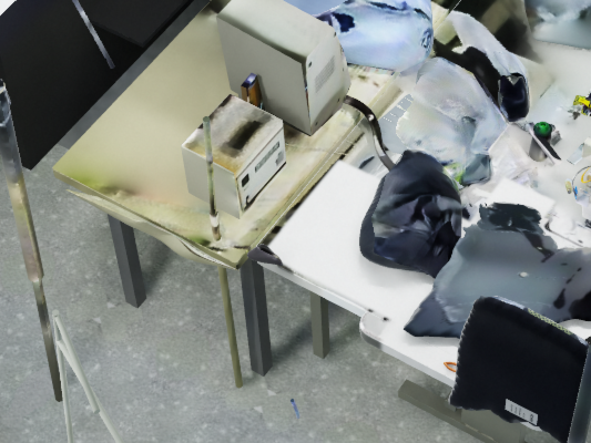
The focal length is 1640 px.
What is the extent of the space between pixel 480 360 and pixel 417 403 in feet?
4.151

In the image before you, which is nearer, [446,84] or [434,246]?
[434,246]

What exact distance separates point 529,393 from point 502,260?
68.0cm

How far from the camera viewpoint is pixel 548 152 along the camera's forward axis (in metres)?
4.573

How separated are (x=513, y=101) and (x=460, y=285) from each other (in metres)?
0.622

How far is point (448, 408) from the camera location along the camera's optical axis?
16.552 ft

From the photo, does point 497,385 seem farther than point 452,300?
No

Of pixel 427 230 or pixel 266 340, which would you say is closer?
pixel 427 230

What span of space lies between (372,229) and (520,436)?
0.884m

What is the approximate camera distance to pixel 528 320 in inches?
141.96

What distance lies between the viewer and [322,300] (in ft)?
16.403

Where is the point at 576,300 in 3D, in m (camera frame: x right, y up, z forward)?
(0.743, -0.210, 4.349)

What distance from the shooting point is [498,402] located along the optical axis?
12.903ft

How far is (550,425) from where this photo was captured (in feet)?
12.697

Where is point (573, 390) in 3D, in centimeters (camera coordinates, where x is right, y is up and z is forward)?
(62.8, -38.1, 370.3)

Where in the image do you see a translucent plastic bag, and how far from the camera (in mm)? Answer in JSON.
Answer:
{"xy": [444, 92], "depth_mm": 4780}

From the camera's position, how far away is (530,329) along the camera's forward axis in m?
3.611

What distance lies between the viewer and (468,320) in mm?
3756
